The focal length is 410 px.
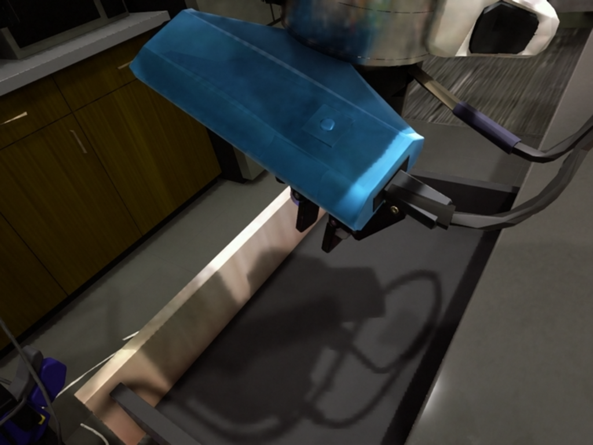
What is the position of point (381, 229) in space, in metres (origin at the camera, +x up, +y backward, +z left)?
(-0.004, -0.275, -0.056)

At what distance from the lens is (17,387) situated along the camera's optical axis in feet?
1.731

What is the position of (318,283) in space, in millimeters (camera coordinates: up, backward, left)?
(-83, -570, -30)

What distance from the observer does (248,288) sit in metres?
0.566

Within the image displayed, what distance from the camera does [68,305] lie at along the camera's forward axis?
181.6cm

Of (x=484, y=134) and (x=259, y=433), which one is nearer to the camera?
(x=484, y=134)

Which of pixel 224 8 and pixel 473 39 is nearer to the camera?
pixel 473 39

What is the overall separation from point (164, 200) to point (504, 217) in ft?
6.604

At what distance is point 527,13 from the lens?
0.606 feet

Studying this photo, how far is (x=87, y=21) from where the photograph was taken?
65.88 inches

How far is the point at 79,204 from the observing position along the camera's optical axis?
5.514 ft

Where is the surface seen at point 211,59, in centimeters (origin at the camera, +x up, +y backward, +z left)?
(7.1, -18.1, 3.7)

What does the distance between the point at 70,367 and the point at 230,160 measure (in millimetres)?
1204

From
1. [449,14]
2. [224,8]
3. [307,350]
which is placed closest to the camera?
[449,14]

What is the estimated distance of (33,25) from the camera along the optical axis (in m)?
1.525

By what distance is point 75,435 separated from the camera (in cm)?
132.8

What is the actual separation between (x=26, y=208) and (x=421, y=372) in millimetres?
1576

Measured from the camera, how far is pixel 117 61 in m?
1.668

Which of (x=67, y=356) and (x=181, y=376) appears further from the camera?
(x=67, y=356)

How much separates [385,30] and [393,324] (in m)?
0.386

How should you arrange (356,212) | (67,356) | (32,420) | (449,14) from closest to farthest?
1. (356,212)
2. (449,14)
3. (32,420)
4. (67,356)

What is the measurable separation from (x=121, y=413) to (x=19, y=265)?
140.3 centimetres

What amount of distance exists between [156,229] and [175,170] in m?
0.324
